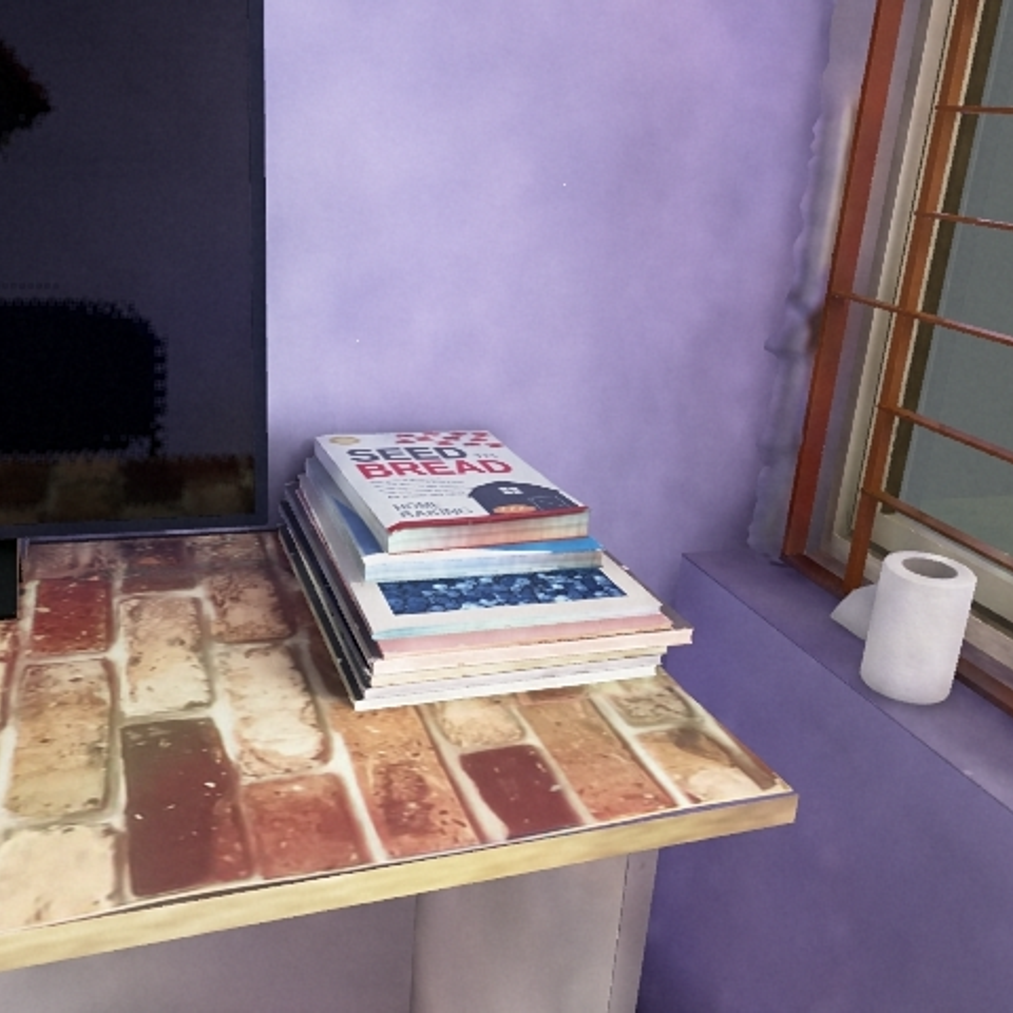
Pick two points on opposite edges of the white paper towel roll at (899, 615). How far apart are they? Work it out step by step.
Real size ≈ 11.8 cm
Edges: (880, 694), (916, 550)
Size in pixels = √((916 - 880)² + (694 - 550)²) = 148 px
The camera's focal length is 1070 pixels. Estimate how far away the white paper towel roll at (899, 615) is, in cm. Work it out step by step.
Distance = focal length · real size / size in pixels = 1070 · 11.8 / 148 = 85.3 cm
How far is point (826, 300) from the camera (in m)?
1.008
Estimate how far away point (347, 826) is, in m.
0.542
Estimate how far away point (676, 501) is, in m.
1.066
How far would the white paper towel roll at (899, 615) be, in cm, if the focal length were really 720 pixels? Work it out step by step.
Distance = focal length · real size / size in pixels = 720 · 11.8 / 148 = 57.4 cm
